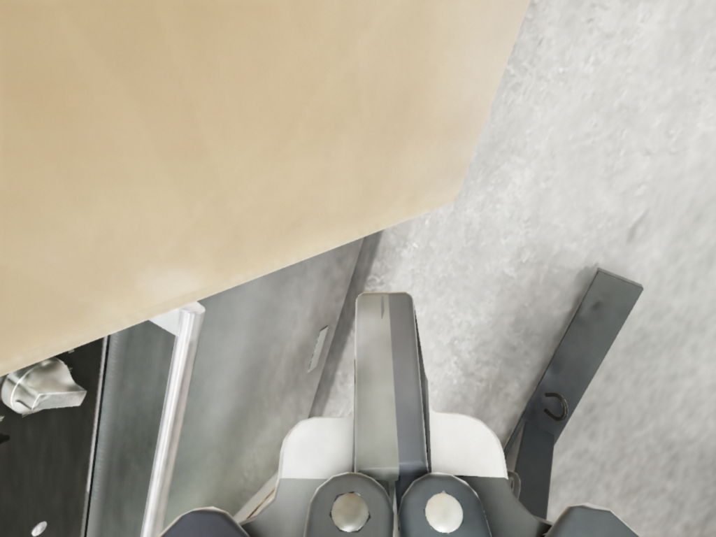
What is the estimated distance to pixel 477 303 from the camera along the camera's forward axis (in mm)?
874

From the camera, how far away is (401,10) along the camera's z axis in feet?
0.222

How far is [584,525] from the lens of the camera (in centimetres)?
6.5

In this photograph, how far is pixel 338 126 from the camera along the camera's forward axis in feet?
0.214

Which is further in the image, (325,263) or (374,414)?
(325,263)

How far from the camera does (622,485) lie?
837 mm

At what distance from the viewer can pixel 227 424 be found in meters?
0.597

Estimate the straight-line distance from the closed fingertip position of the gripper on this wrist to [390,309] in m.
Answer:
0.013

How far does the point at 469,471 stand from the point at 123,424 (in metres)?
0.414

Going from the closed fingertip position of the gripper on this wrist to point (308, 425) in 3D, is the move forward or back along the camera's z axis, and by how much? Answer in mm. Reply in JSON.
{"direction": "back", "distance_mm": 26}

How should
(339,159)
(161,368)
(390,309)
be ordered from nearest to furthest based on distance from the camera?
(339,159) < (390,309) < (161,368)

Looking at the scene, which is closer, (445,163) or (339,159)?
(339,159)

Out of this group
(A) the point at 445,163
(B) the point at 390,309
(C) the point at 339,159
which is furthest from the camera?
(A) the point at 445,163

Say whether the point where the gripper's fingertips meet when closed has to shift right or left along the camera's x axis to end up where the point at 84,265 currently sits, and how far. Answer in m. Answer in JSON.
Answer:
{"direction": "left", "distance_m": 0.027}

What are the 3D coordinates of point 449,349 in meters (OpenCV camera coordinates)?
(0.173, 0.154, 0.916)

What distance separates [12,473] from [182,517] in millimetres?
353

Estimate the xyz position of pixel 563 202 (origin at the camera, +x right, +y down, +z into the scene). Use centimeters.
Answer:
(33.0, -10.6, 77.9)

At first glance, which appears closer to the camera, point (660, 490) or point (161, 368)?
point (161, 368)

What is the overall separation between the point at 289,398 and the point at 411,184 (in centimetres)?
70.3

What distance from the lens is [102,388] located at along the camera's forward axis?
1.229 ft

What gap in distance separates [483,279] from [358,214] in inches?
31.78

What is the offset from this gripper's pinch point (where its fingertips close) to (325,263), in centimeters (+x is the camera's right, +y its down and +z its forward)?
(-5.0, -1.8, 56.2)

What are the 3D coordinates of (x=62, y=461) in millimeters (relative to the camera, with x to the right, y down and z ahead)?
(-223, 146, 366)

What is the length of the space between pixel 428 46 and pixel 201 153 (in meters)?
0.054

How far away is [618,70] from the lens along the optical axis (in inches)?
27.95

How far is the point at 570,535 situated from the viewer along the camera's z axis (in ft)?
0.211

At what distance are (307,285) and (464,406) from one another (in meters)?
0.461
